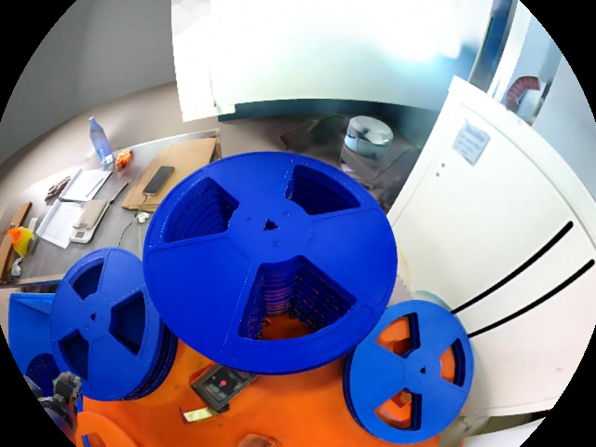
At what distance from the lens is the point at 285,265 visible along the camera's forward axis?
248mm

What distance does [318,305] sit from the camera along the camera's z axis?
29.4 cm

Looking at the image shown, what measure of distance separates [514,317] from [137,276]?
2.662ft

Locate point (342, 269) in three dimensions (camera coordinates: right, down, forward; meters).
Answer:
(0.049, 0.051, 0.235)

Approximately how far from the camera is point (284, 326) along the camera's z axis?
404mm

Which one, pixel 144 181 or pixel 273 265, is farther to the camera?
pixel 144 181

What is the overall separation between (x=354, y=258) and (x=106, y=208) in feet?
2.981

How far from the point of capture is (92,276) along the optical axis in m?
0.322

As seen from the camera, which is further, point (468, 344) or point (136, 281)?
point (468, 344)

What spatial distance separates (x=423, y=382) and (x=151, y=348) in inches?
20.14

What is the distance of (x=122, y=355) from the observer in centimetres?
23.5

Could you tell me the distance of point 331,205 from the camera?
36.9 centimetres

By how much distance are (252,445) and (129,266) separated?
1.415ft

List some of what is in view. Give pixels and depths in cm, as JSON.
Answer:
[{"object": "black phone", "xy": [154, 191], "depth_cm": 67.0}, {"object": "blue spool", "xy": [108, 375], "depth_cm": 20.2}, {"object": "brown cardboard sheets", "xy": [195, 151], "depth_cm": 86.0}, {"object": "white record book", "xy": [60, 231], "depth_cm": 51.3}]

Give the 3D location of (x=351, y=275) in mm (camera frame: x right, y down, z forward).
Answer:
(60, 58, 232)

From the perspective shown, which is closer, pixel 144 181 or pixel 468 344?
pixel 468 344

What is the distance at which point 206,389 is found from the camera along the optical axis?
30.6 cm

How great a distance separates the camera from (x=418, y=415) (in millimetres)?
267
